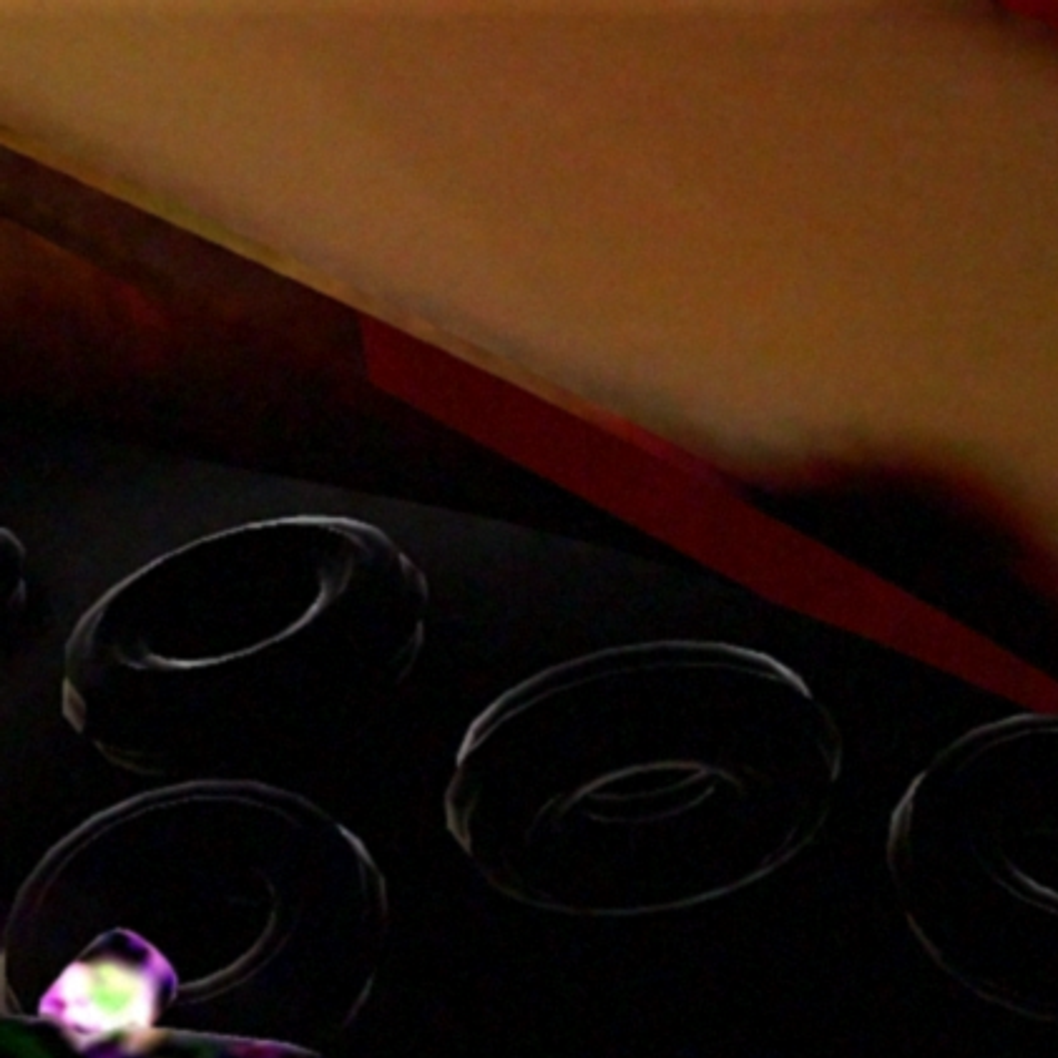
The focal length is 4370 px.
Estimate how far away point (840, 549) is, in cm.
64.8
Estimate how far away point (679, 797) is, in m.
0.576
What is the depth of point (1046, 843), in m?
0.593
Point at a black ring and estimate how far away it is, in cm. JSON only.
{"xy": [556, 823], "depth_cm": 55.8}
